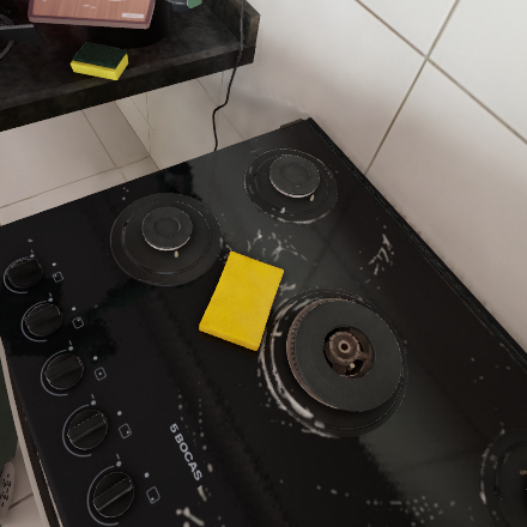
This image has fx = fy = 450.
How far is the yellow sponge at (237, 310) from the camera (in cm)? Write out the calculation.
Actual size ≈ 11.9 cm
Edges: (227, 340), (256, 259)
Size in pixels = √((256 - 227)² + (340 - 259)²) = 86 px
Distance from the camera = focal length × actual size / size in pixels = 450 × 11.9 / 86 = 62.3 cm
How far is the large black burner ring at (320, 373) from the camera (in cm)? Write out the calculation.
Actual size ≈ 13.9 cm
Edges: (297, 330), (398, 381)
Size in pixels = √((398 - 297)² + (381 - 330)²) = 113 px
Distance from the camera = focal length × actual size / size in pixels = 450 × 13.9 / 113 = 55.4 cm
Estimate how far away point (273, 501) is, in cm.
48.3
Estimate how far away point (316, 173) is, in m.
0.73
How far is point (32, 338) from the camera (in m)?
0.54
